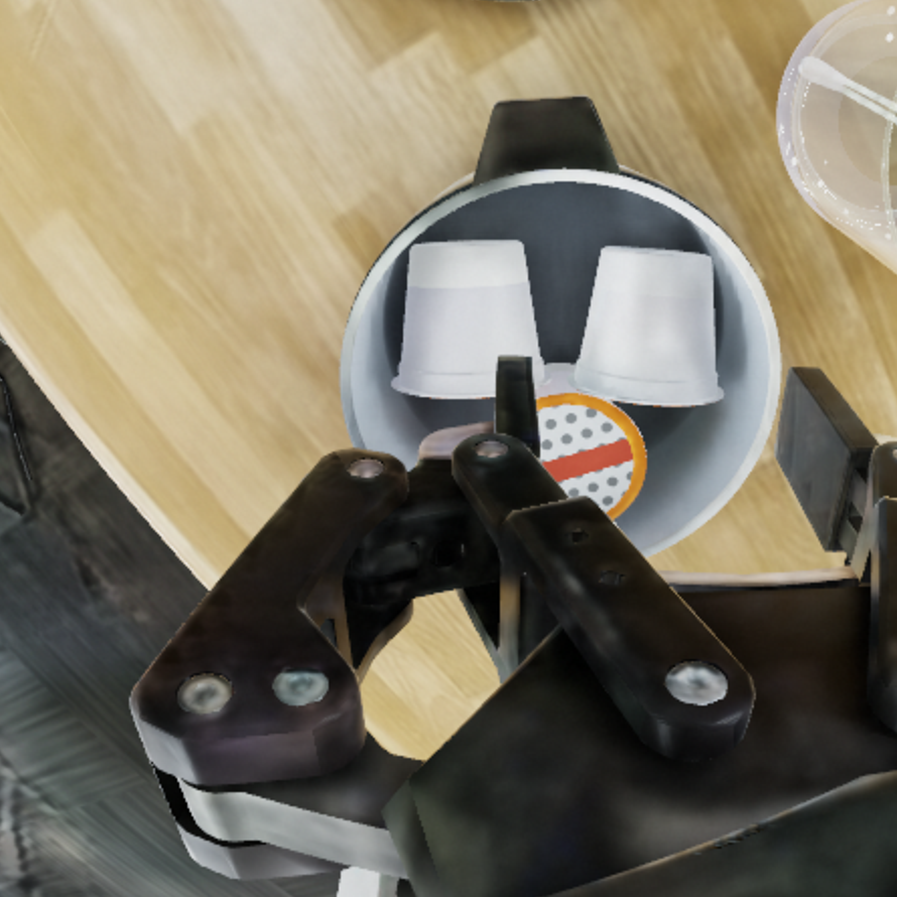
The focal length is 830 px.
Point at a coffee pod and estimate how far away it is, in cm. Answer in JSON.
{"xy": [676, 355], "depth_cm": 24.3}
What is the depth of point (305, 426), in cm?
30.2
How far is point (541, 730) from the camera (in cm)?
7.8
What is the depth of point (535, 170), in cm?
20.9
